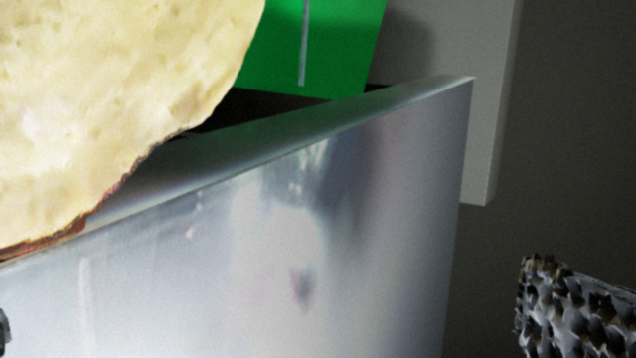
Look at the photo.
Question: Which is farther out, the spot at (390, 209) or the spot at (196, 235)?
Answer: spot at (390, 209)

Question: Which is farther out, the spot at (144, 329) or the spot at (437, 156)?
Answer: spot at (437, 156)

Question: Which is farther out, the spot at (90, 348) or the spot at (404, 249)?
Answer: spot at (404, 249)

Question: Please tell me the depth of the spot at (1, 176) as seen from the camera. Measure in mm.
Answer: 332

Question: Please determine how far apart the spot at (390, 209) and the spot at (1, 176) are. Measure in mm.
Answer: 962

